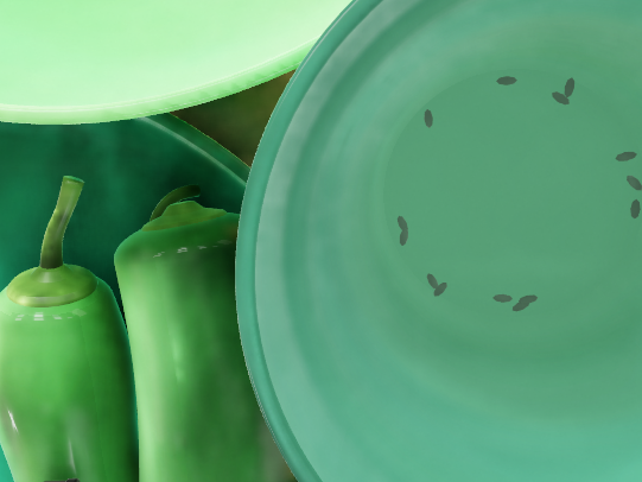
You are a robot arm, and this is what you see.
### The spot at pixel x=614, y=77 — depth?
12.2 cm

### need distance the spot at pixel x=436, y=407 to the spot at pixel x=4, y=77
8.1 cm

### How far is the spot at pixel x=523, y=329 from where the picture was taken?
13.9 cm

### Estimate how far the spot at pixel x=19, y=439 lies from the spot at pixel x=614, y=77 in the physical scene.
12.6 cm

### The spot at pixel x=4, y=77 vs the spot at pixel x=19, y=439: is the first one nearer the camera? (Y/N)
Y

